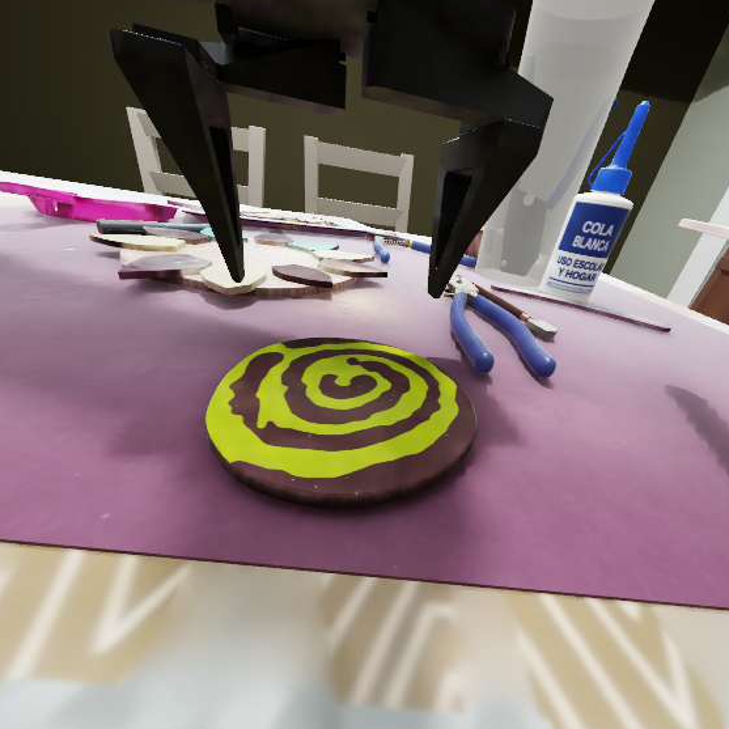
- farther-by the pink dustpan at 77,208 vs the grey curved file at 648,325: 14.5 centimetres.
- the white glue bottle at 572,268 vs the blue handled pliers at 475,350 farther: The white glue bottle.
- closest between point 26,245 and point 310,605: Point 310,605.
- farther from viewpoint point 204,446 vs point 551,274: Point 551,274.
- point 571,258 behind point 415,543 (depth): 25.9 centimetres.
